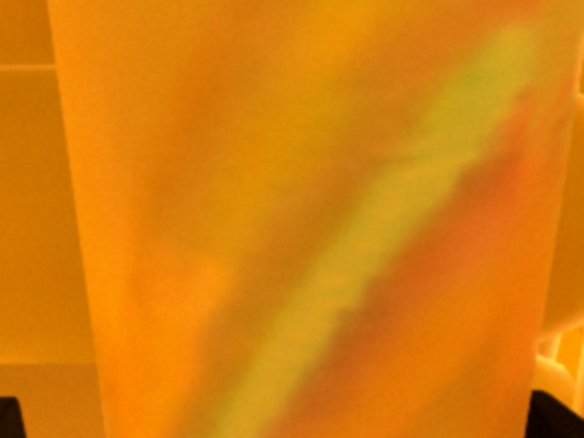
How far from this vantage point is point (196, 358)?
0.293 feet

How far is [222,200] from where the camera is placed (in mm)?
80

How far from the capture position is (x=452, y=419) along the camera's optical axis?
94mm

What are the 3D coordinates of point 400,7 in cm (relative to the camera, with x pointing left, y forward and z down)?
(-0.8, 7.1, -1.5)

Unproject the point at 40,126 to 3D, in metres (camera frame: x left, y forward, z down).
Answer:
(0.037, 0.143, -0.014)

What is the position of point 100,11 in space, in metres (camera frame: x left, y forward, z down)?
(0.015, 0.077, -0.017)

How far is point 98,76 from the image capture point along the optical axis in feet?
0.27

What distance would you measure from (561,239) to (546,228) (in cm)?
5.4

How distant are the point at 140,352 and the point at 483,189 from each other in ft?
0.12

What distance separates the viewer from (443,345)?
0.292 feet

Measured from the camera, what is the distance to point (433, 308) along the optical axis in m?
0.09

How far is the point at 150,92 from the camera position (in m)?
0.08

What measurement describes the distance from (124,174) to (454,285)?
0.03 metres

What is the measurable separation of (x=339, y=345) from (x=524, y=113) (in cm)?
2.5

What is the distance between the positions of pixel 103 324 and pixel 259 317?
0.87 inches

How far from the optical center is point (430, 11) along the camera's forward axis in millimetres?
72

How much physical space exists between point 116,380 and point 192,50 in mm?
41

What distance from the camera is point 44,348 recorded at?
0.496 ft
